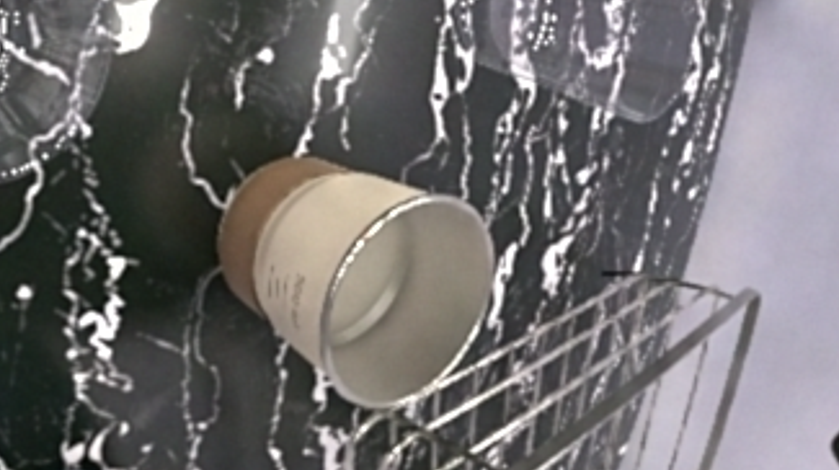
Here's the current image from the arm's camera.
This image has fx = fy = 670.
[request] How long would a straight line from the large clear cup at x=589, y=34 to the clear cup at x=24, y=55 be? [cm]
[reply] Around 20.0 cm
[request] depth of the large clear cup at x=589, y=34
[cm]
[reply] Around 25.1 cm
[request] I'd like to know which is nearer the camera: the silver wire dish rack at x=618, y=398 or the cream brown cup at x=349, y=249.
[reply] The cream brown cup
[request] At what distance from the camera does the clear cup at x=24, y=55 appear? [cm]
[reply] Around 16.2 cm
